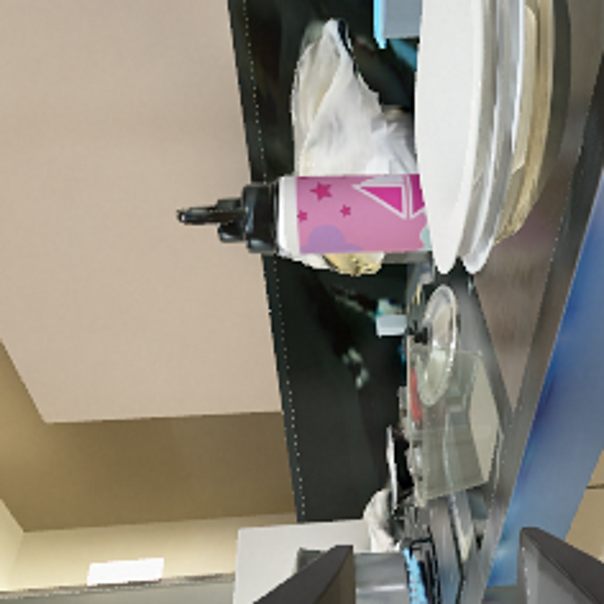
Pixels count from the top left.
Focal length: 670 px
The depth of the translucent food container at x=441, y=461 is 24 in.
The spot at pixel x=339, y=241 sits 24 in from the camera.
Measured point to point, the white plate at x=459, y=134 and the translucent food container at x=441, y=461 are 12 in apart.
